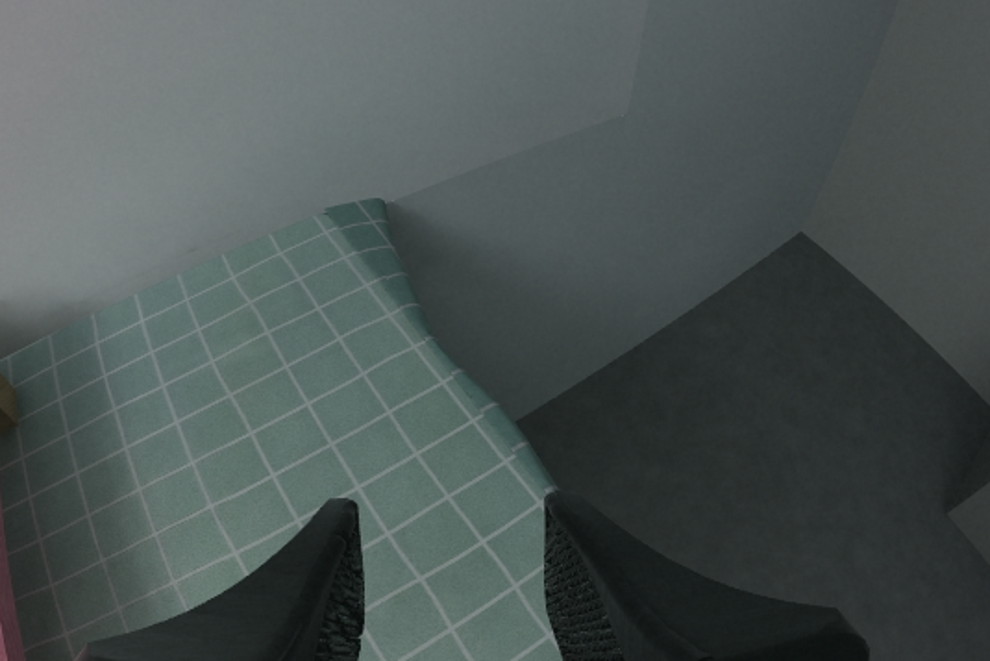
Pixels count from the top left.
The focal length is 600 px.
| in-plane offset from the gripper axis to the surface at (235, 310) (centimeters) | left: 17.3 and down: 3.8 |
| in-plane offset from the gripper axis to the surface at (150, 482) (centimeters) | left: 21.1 and down: 14.0 |
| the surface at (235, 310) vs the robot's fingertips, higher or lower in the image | higher |
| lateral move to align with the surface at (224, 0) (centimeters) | left: 16.0 |
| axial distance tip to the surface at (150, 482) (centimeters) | 26.1 |
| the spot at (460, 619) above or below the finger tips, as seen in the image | below |
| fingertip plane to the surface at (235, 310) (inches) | 15.5 |
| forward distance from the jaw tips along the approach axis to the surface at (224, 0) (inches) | 13.2 |
